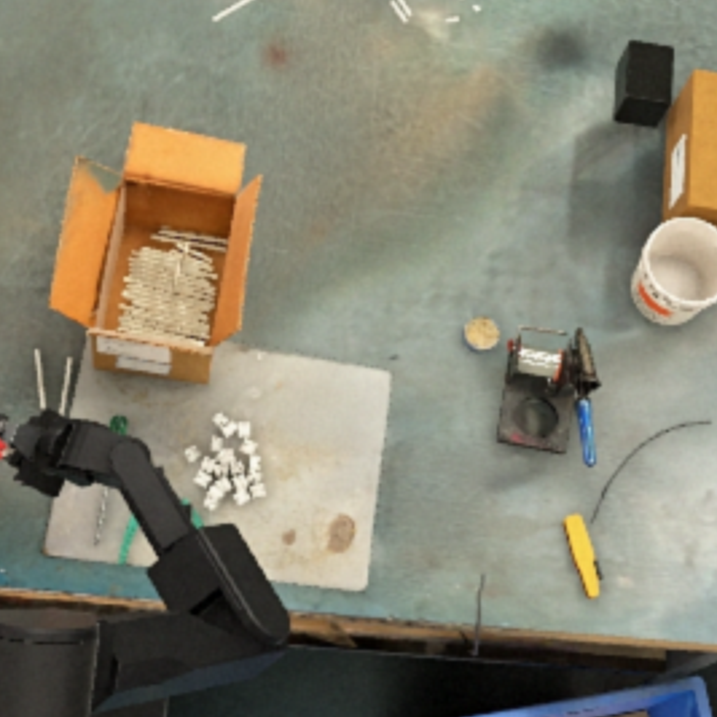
**Question:** Tell me the width of the cardboard box @ [98, 210] in the real world. Use feet. Leave out the unit.
**Answer:** 0.8

**Question:** Tell me the actual length of the cardboard box @ [98, 210]. Use feet. Leave out the unit.
**Answer:** 1.2

**Question:** how far away is the black soldering iron stand from the camera in this shot
Use feet. Leave out the unit.
**Answer:** 8.1

